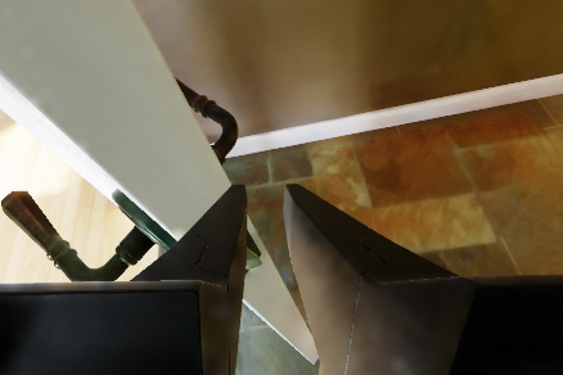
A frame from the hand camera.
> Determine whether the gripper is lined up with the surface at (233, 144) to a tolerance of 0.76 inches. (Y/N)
N
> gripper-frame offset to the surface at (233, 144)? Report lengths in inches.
0.3 inches to the left, 1.4 inches down and 5.5 inches forward
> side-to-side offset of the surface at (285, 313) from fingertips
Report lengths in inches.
1.8 inches to the right
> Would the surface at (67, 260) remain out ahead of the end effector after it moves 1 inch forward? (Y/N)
Y
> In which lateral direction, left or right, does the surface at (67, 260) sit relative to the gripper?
Left
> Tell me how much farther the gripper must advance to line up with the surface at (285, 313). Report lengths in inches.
7.5 inches
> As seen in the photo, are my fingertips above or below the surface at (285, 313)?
Above
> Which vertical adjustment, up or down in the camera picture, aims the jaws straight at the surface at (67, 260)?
Down
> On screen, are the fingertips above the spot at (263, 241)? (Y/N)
Y
